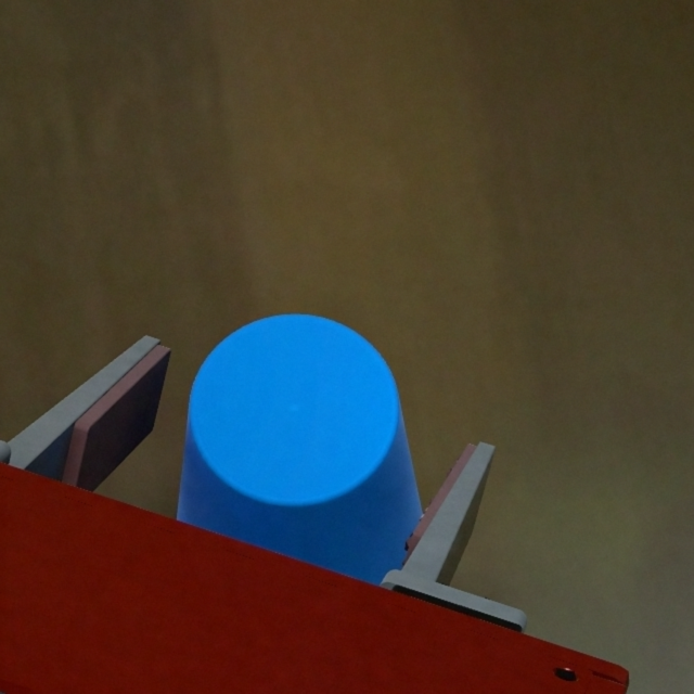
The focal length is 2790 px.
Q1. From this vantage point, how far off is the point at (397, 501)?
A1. Its depth is about 0.578 m.

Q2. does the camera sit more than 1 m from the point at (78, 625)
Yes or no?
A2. no

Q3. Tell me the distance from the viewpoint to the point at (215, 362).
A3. It's 0.565 m away.

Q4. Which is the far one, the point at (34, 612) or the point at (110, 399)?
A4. My answer is the point at (110, 399).

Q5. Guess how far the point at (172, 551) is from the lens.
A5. About 0.465 m.

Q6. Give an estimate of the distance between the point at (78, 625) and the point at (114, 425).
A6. 0.127 m

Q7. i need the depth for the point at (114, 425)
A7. Estimated at 0.555 m.

